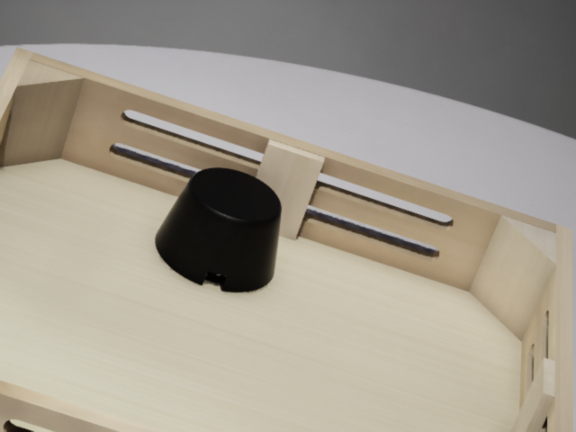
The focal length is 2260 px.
From the viewpoint of this photo, point 3,312 is 1.027 m away.
Judging by eye, point 273,79 is 1.302 m from the camera.
From where the picture was taken, point 367,230 is about 1.192 m away.
Point 273,79 and point 367,230 are 0.149 m apart.
From the lens, point 252,90 is about 1.283 m away.
In camera coordinates, point 459,289 has a depth of 1.166 m.
The straight-line distance between point 459,289 and point 252,90 is 0.194 m.
